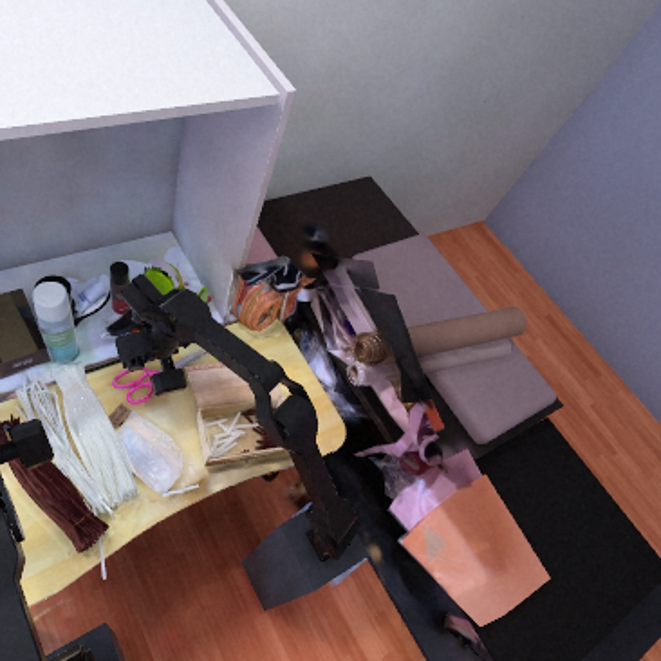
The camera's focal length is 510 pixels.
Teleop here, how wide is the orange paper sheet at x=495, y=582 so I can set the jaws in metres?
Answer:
0.263m
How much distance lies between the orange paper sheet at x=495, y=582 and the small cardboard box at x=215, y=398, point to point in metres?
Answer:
0.719m
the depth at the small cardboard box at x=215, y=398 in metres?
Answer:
1.112m
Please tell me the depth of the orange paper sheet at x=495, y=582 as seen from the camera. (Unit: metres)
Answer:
1.095m
